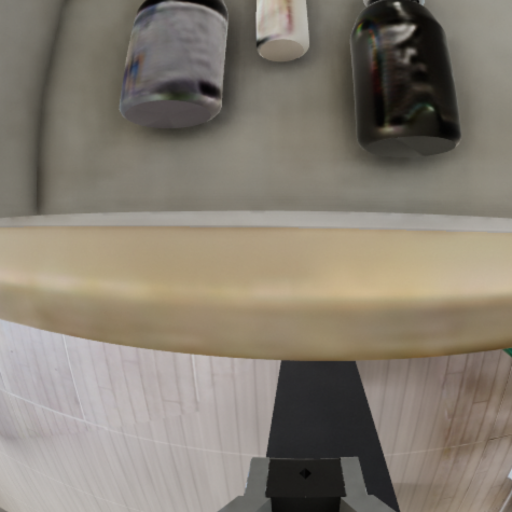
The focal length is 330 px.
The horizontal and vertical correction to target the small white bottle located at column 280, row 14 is 0.010 meters to the left and 0.166 meters up.
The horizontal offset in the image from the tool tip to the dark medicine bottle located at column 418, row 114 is 0.042 meters to the right.
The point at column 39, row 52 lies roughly 0.256 meters from the fingertips.
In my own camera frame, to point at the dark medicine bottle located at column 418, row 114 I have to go up.
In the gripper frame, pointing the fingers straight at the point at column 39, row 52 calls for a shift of 0.166 meters to the left and 0.182 meters up.
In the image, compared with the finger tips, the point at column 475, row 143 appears higher.
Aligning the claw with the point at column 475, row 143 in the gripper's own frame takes 0.091 meters to the right and 0.113 meters up.
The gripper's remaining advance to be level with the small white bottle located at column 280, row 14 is 0.057 meters.
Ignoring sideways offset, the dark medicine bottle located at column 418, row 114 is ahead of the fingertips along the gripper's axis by 0.037 meters.
